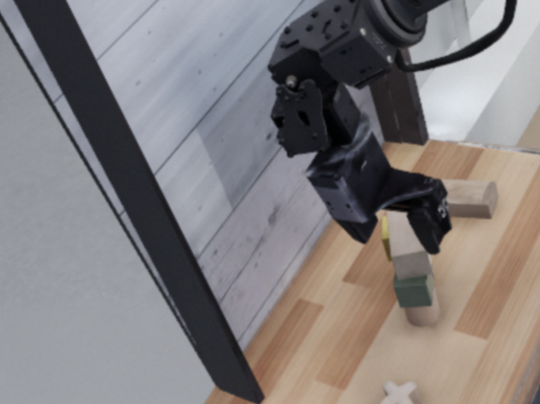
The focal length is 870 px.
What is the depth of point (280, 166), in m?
0.752
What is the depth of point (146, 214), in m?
0.589
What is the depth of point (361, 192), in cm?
56.4
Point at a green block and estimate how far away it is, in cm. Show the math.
Position in the image: (415, 298)
Edge pixels: (394, 289), (433, 289)
Size in pixels = 433 − 394 = 39 px
Physical size ≈ 3.3 cm
Distance from the camera = focal length × physical size / size in pixels = 870 × 3.3 / 39 = 73.6 cm
